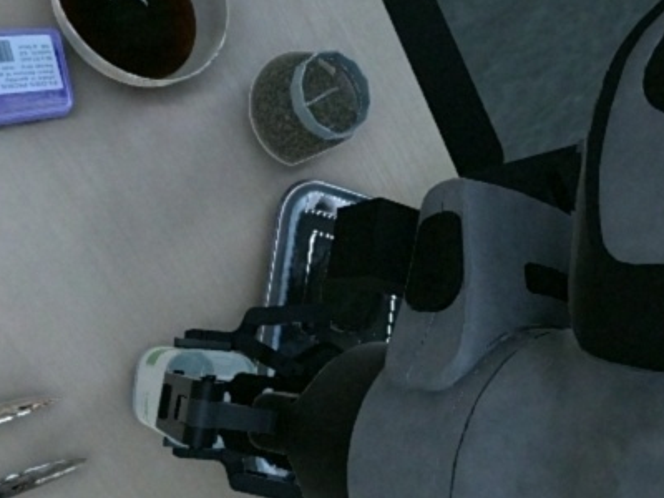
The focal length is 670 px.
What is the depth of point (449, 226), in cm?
19.8
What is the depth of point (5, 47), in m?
0.423
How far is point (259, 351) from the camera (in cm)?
45.0
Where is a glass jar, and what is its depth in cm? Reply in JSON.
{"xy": [283, 115], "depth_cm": 48.9}
